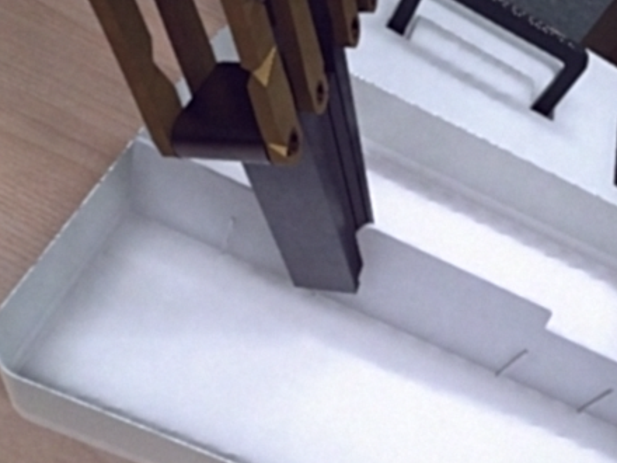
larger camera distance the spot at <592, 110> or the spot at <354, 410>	The spot at <592, 110>
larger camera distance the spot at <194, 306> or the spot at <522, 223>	The spot at <522, 223>
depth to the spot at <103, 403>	20.0 cm
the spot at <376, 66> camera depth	34.7 cm
